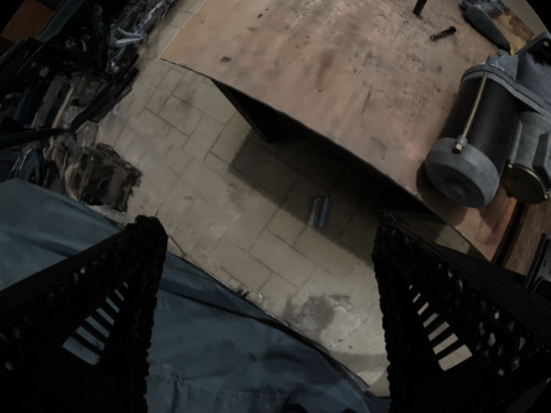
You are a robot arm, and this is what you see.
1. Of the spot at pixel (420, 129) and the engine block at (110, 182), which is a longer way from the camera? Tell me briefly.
The engine block at (110, 182) is deeper.
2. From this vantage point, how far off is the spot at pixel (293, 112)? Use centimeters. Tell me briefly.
25.7 centimetres.
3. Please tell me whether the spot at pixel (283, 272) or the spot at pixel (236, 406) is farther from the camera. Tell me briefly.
The spot at pixel (283, 272) is further away.
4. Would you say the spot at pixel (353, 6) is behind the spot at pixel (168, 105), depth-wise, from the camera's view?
no
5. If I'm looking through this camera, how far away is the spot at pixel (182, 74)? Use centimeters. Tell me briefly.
About 79.9 centimetres.
